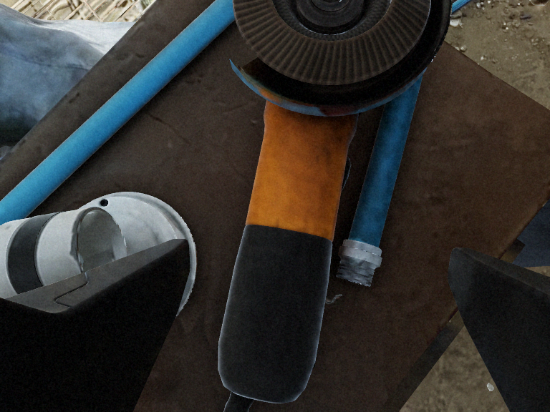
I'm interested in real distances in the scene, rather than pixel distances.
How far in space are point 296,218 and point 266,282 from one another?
41mm

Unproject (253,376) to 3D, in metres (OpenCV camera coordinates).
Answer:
(-0.012, 0.093, 0.212)

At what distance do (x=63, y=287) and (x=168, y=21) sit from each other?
313mm

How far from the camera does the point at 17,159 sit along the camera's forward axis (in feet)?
1.02

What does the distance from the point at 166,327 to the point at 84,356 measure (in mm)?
32

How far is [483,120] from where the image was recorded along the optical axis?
0.984 feet

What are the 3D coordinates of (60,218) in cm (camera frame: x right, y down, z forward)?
(-10.9, 0.6, 19.7)

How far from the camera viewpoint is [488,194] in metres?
0.29

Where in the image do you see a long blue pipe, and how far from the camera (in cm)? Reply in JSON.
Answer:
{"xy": [12, 211], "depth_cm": 28.4}

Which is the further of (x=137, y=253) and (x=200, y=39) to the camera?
(x=200, y=39)

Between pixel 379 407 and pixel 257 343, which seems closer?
pixel 257 343

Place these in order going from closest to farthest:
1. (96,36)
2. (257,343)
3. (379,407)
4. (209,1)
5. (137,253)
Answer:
(137,253) < (257,343) < (379,407) < (209,1) < (96,36)

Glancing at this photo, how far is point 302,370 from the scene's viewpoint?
8.50 inches

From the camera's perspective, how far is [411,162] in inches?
11.67

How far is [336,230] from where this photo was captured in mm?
289

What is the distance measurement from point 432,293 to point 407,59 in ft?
0.53

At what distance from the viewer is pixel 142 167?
0.31m

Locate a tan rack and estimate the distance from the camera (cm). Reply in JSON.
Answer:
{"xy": [76, 10], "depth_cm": 84.6}

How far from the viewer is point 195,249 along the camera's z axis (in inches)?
11.40
